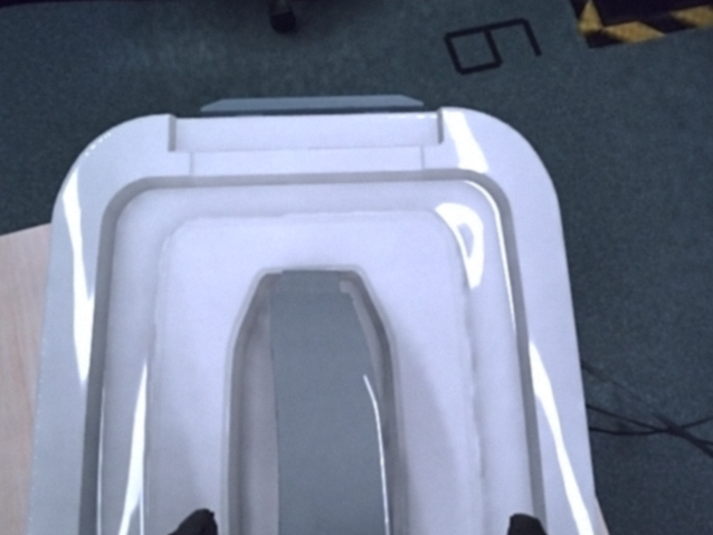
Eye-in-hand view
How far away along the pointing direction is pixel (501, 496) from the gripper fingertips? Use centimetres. 3.5
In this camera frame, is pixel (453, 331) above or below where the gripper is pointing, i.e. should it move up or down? up
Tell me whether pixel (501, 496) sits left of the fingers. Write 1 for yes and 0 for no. 0
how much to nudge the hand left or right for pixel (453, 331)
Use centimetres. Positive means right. 2.8
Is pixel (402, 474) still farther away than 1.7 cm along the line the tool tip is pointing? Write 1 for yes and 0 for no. 1
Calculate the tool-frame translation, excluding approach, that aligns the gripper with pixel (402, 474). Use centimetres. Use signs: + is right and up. (1.2, -2.3)
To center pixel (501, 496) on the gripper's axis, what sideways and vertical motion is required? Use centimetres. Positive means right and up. (4.3, -3.2)
